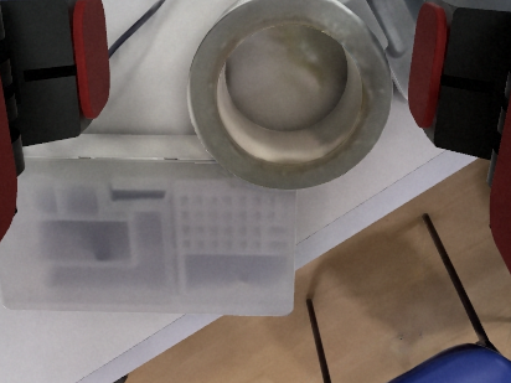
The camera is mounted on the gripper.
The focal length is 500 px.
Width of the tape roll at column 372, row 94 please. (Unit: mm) around 103 millimetres
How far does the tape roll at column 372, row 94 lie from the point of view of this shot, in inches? around 9.9 inches
